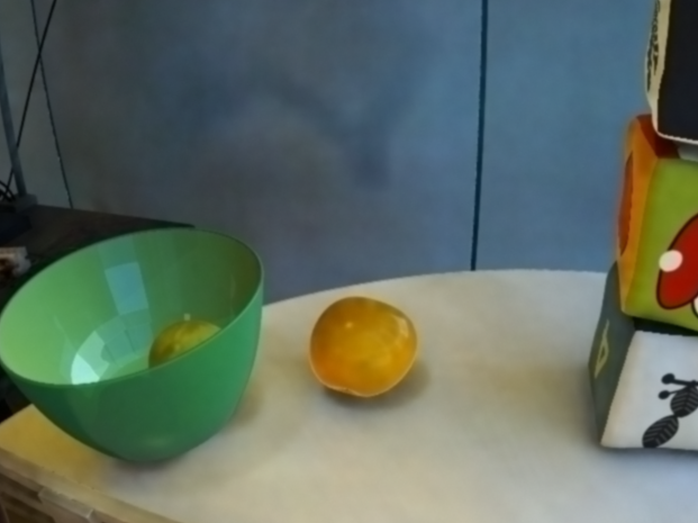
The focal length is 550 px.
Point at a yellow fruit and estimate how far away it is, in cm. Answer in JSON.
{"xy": [373, 352], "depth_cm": 29.2}
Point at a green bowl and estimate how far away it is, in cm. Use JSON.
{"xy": [60, 355], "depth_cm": 29.9}
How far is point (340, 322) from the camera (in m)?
0.295
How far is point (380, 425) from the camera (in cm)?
30.5
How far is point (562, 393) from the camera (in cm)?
32.0
